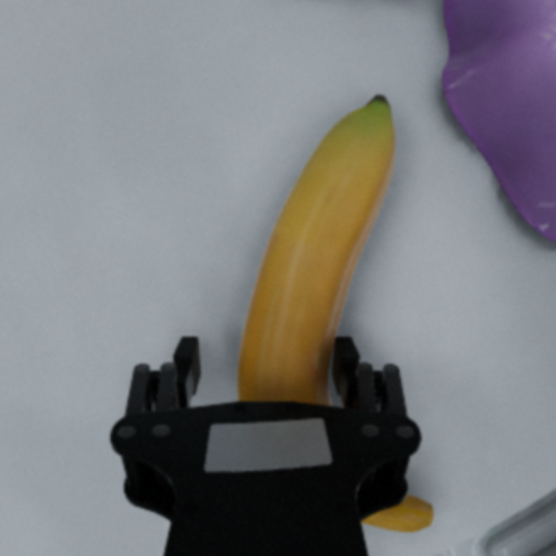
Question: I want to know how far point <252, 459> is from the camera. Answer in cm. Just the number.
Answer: 10.3

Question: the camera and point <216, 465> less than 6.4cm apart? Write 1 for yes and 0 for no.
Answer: 0

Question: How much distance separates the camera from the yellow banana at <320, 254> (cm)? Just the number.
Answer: 15.7

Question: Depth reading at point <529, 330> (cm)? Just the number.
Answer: 18.1

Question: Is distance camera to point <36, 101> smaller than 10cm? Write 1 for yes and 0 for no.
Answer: 0

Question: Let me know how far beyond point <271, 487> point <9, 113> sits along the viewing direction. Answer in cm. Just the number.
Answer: 13.5

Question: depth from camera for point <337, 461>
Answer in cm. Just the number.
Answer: 10.2

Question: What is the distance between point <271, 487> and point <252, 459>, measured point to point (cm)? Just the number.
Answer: 1.1

